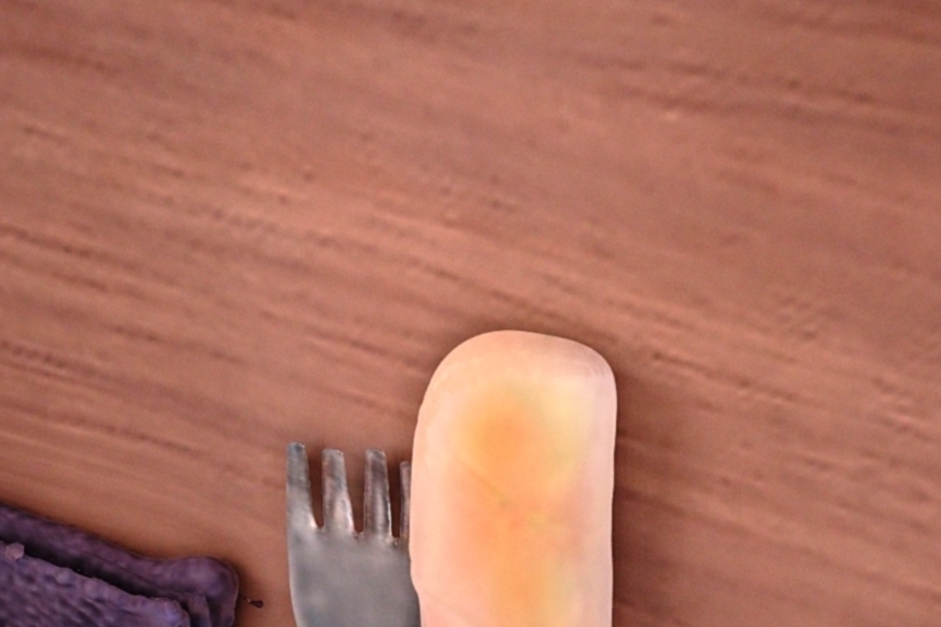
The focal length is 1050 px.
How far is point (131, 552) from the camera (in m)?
0.198
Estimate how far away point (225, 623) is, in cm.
19.4
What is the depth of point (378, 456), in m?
0.180
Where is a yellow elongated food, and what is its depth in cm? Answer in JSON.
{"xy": [513, 460], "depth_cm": 15.5}
